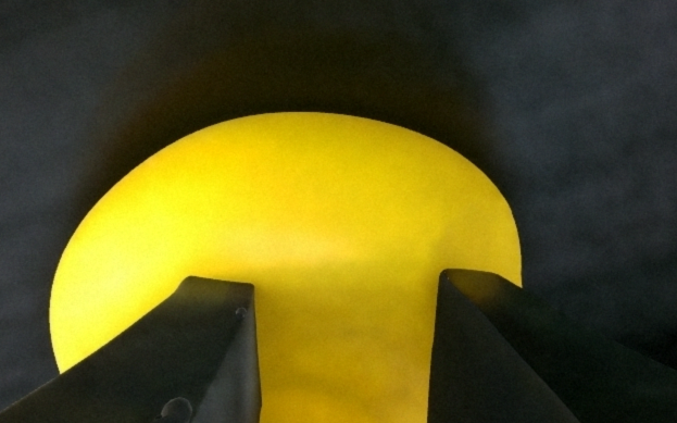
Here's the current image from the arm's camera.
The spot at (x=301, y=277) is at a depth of 71 mm.
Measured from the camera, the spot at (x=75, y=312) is 83 mm away.
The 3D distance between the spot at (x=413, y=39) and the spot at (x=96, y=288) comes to 37 mm.
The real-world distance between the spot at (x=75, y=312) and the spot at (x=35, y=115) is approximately 20 mm.
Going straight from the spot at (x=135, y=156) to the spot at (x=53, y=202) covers 11 mm.
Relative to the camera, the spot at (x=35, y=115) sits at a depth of 87 mm.
